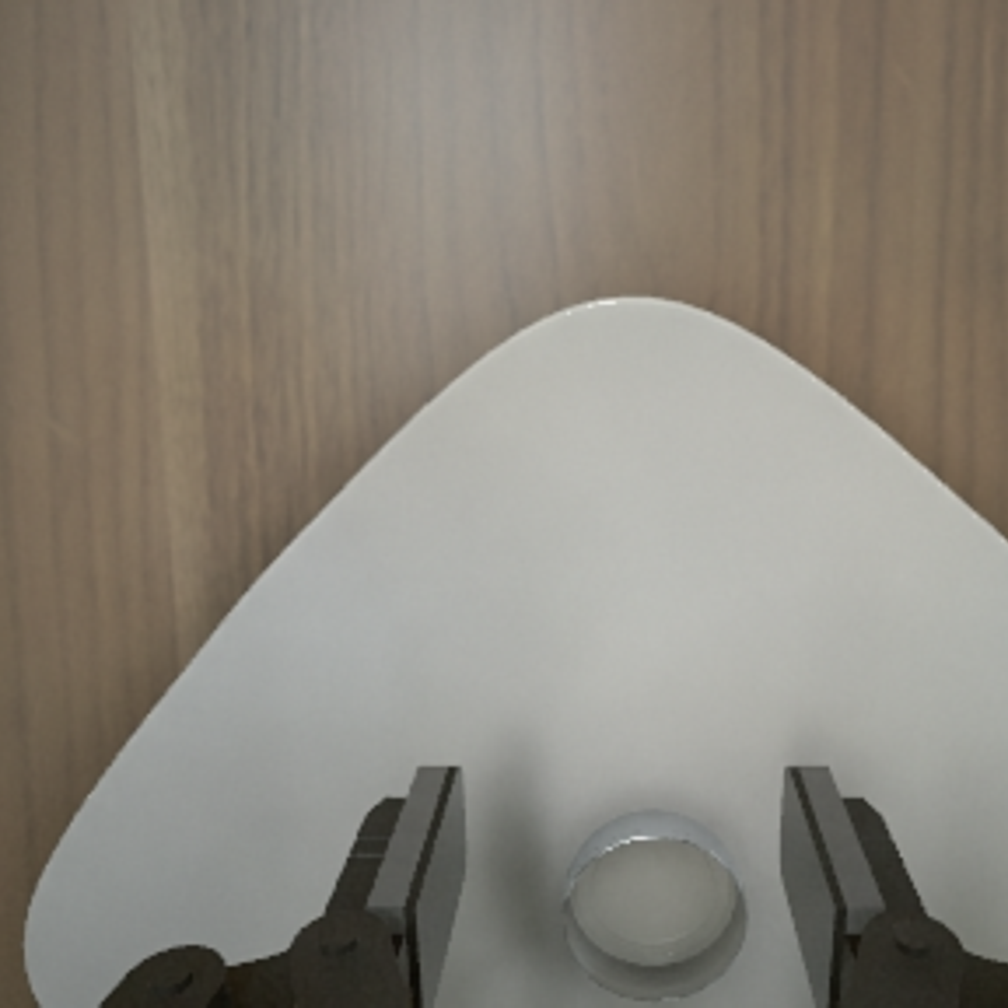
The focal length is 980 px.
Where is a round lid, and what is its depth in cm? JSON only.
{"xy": [624, 894], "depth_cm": 21.6}
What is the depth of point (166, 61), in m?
0.19
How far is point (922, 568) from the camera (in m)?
0.20
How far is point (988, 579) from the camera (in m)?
0.19
